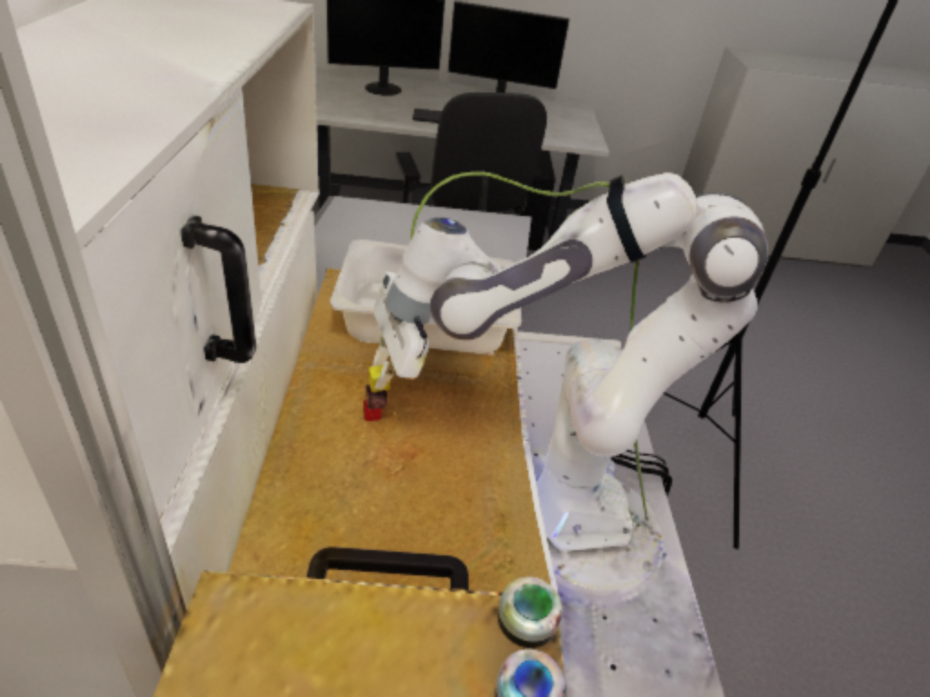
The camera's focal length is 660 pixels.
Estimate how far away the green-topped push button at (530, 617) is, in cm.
70.7
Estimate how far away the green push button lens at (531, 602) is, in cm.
74.9
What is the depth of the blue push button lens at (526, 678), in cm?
67.8
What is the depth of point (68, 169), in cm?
62.7
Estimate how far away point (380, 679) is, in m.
0.699
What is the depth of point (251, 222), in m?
1.027
